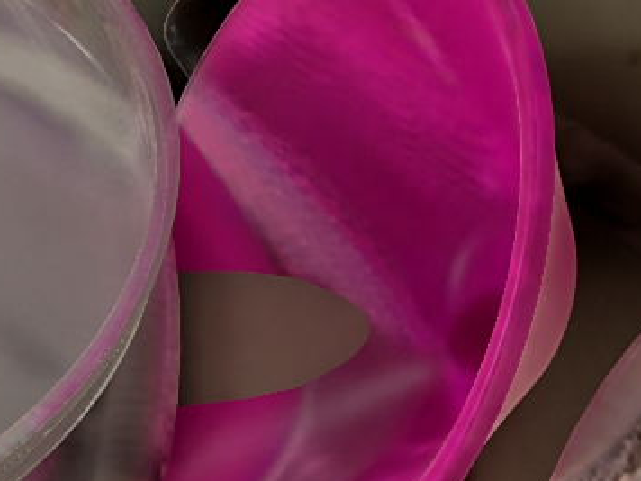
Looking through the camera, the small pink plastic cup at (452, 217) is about 193 millimetres away.
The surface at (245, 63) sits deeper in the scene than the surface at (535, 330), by 53 millimetres.
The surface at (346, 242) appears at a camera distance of 198 millimetres.
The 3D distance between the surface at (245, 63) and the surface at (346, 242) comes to 31 millimetres.
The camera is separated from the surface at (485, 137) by 181 millimetres.
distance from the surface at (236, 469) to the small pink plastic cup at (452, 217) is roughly 49 millimetres
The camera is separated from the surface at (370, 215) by 197 millimetres.
